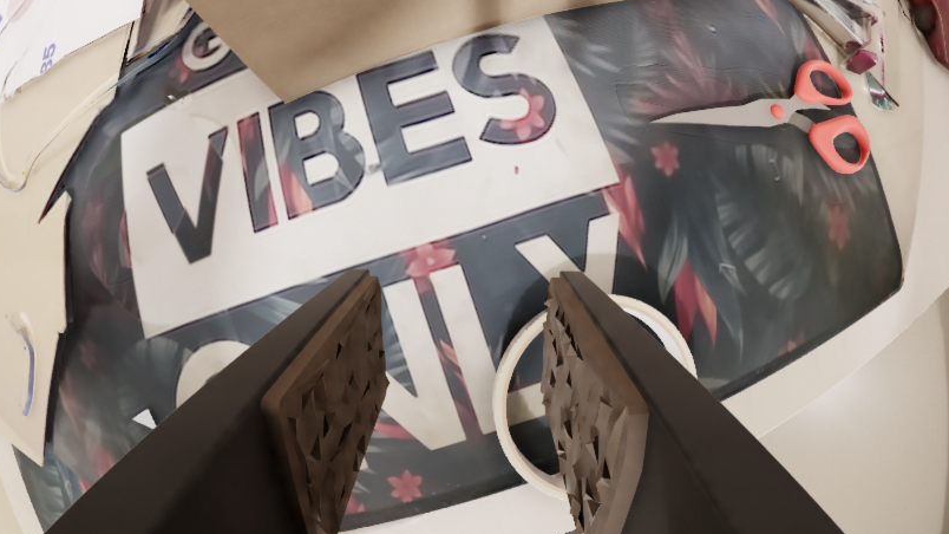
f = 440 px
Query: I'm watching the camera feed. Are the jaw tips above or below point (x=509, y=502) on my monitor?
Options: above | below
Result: above
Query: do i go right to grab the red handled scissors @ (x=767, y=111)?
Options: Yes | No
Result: Yes
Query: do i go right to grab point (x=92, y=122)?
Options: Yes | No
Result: No
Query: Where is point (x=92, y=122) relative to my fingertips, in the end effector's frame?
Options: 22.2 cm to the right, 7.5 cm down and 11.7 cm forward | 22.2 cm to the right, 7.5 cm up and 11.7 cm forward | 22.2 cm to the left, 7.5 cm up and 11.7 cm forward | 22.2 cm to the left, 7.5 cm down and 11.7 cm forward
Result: 22.2 cm to the left, 7.5 cm up and 11.7 cm forward
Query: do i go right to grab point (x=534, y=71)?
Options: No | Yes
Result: Yes
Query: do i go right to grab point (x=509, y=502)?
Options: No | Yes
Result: Yes
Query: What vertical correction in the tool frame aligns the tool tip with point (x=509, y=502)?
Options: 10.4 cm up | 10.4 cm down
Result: 10.4 cm down
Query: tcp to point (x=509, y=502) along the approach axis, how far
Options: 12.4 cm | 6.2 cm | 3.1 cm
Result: 6.2 cm
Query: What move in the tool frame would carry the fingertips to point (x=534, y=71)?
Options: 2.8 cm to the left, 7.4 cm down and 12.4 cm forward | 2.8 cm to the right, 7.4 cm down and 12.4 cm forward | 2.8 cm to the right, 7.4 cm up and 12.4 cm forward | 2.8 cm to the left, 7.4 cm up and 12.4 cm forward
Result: 2.8 cm to the right, 7.4 cm up and 12.4 cm forward
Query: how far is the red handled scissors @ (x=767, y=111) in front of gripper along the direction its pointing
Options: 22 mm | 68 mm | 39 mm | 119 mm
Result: 119 mm
